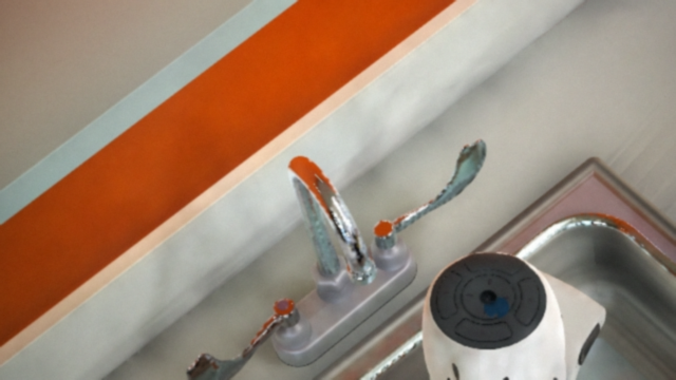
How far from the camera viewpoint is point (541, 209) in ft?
5.59

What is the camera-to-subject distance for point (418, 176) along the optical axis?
68.73 inches

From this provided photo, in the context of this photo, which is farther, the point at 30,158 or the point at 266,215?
the point at 266,215

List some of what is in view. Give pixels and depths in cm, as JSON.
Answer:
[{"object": "faucet spout", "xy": [312, 202], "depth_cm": 154.9}, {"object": "faucet handle", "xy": [217, 368], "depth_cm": 157.6}]

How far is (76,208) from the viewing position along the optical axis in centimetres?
155.3

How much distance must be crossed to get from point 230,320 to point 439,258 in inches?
7.08

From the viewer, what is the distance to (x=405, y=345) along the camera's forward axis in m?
1.66

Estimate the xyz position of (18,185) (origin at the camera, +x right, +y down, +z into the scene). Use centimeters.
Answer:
(-18.2, -0.3, 117.6)

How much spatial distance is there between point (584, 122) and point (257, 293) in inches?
12.32

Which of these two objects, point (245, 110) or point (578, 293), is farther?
point (245, 110)

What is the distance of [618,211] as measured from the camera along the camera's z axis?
1692 millimetres

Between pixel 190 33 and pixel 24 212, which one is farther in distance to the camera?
pixel 24 212

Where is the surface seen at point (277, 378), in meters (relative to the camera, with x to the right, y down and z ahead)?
(-0.049, 0.152, 1.663)

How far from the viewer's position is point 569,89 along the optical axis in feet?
5.80

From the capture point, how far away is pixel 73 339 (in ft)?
5.34

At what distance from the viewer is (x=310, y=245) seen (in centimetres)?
172.7

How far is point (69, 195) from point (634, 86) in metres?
0.51

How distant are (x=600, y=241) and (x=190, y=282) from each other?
1.120 ft
